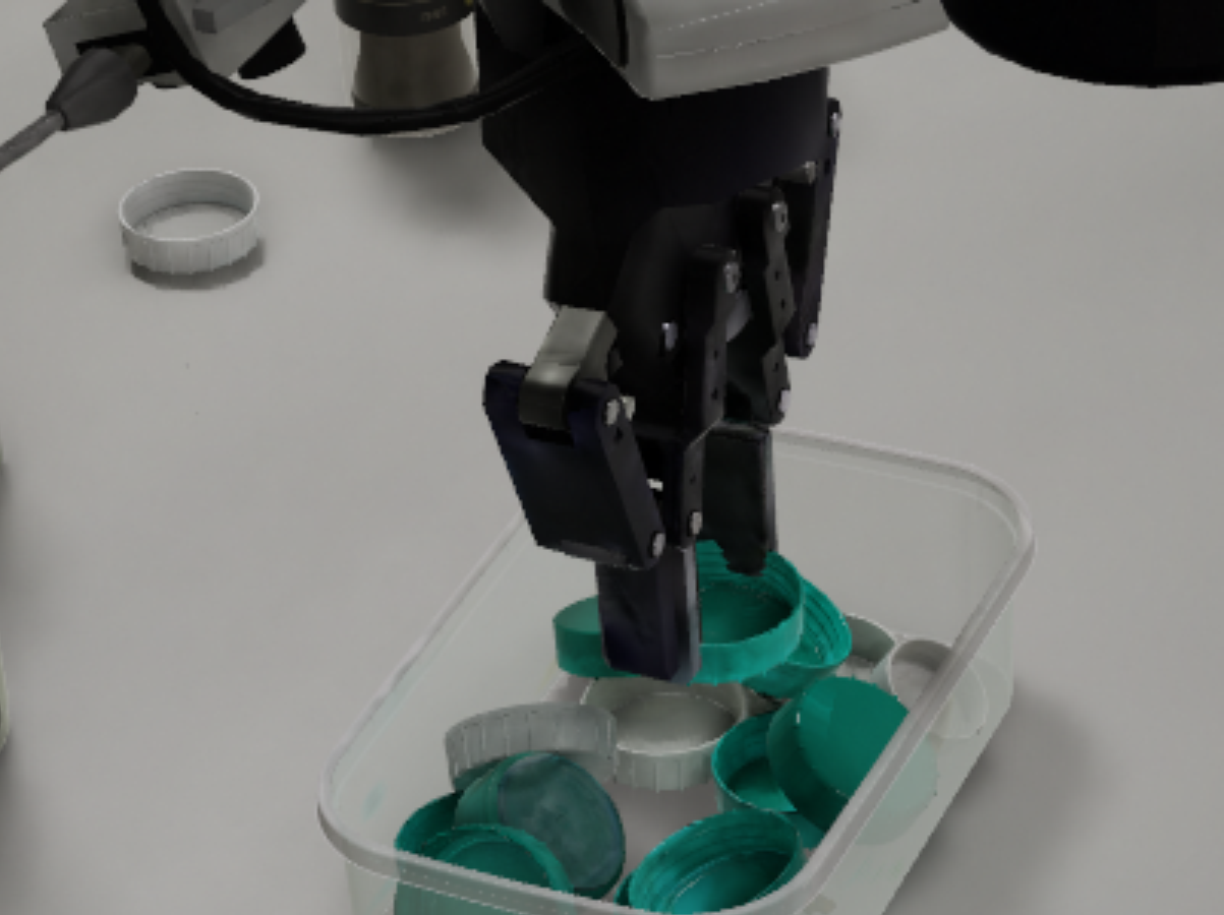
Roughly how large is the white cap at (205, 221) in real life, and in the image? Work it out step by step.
Actual size ≈ 4.1 cm
Edges: (119, 221), (258, 221)
Apparent size = 258 − 119 = 139 px
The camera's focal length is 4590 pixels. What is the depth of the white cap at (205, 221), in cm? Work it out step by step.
Distance = focal length × actual size / apparent size = 4590 × 4.1 / 139 = 135.4 cm
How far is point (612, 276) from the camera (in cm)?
93.2
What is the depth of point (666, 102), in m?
0.91
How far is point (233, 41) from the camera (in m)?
0.91
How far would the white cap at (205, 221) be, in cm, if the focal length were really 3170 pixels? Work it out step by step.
Distance = focal length × actual size / apparent size = 3170 × 4.1 / 139 = 93.5 cm
